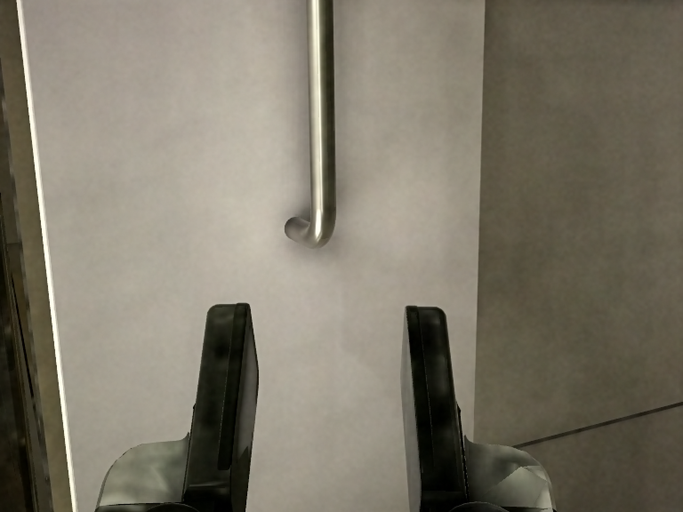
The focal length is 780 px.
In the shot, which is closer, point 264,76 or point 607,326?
point 264,76

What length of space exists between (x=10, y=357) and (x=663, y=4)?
0.349 m

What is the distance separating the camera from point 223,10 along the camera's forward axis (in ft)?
0.793

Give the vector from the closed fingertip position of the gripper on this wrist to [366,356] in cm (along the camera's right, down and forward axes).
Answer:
(1.2, 2.3, 15.1)

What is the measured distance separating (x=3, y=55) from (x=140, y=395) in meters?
0.143

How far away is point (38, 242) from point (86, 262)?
0.088 m

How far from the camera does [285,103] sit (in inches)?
10.10

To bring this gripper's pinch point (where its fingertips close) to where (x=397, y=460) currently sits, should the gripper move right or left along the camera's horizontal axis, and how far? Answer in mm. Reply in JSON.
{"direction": "right", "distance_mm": 25}

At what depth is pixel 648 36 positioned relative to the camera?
39.8 cm

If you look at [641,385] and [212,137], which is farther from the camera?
[641,385]

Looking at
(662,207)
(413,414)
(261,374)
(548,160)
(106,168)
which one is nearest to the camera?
(413,414)

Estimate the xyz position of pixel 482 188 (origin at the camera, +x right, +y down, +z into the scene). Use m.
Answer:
(0.068, -0.033, 0.376)

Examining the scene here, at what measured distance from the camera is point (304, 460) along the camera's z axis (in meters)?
0.289

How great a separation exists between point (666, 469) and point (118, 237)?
385 mm

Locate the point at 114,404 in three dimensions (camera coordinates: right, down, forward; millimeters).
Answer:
(-74, 48, 254)

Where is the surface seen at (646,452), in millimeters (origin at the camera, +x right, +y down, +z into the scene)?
(183, 119, 470)

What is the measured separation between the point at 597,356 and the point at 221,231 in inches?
10.28

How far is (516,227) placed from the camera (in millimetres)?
389

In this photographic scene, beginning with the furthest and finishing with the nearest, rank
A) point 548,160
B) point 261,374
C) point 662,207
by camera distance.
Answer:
point 662,207 > point 548,160 > point 261,374

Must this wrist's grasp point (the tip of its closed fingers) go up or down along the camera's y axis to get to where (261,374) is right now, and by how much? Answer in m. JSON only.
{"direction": "down", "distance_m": 0.027}

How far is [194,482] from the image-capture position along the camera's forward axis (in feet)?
0.352

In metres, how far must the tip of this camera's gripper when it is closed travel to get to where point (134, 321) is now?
0.129

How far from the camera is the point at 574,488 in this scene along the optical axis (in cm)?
45.0

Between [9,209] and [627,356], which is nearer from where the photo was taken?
[627,356]

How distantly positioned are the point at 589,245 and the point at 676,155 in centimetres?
7.2

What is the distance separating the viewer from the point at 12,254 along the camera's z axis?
79.7 cm

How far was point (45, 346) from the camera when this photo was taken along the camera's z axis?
0.327 m
